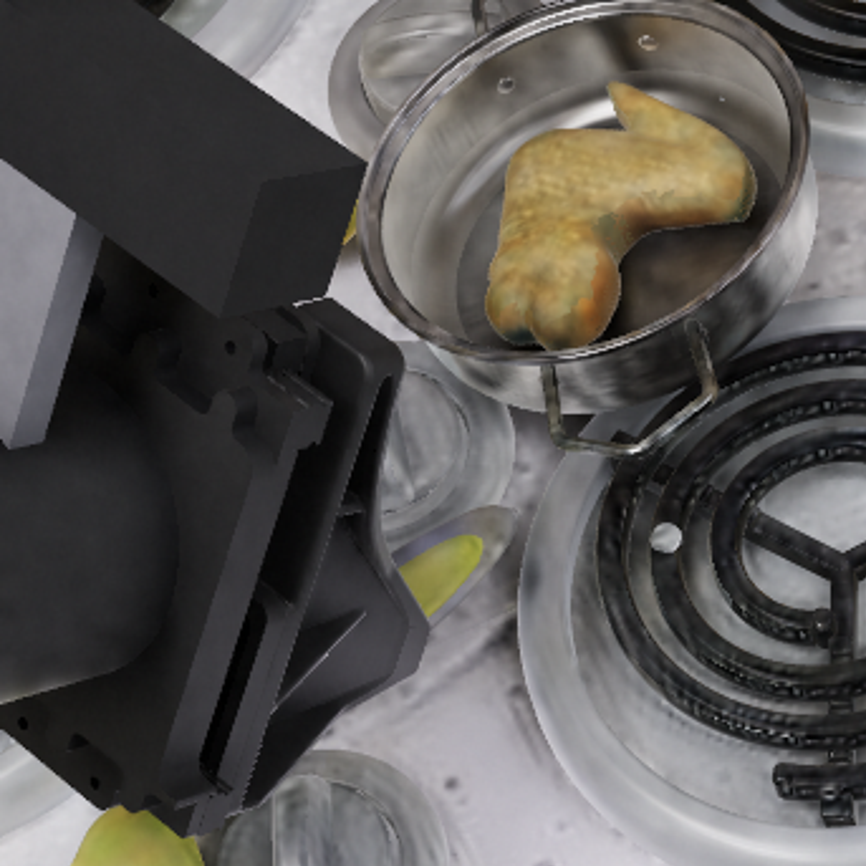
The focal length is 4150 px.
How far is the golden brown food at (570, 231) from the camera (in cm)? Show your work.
Real span ≈ 6.2 cm
Edges: (485, 300), (706, 123)
Span in pixels = √((706 - 485)² + (300 - 123)²) = 283 px
Distance from the camera = focal length · real span / span in pixels = 4150 · 6.2 / 283 = 90.9 cm
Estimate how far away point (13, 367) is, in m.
0.692
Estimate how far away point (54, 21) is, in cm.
67.6
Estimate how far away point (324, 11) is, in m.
0.930
